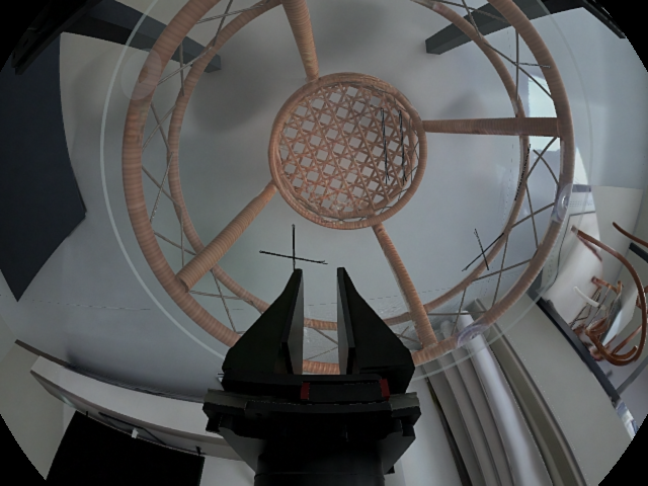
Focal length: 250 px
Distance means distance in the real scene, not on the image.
As the crow flies, the spot at x=187, y=470 to the spot at x=337, y=384 is 1.345 meters.
As the crow flies, the spot at x=352, y=449 to the spot at x=395, y=447 is 0.018 meters.
As the crow flies, the spot at x=220, y=406 to the spot at x=128, y=438 is 1.606 meters.
From where the picture was taken, the spot at x=395, y=447 is about 0.074 meters away.
From the lens, the spot at x=337, y=384 is about 0.081 meters away.
Measured from the camera, the spot at x=220, y=406 is 0.073 meters away.
Comparing how far the spot at x=187, y=470 and the spot at x=352, y=449 are from the camera, the nearer is the spot at x=352, y=449.
The nearer to the camera, of the spot at x=354, y=440 and the spot at x=128, y=438, is the spot at x=354, y=440.
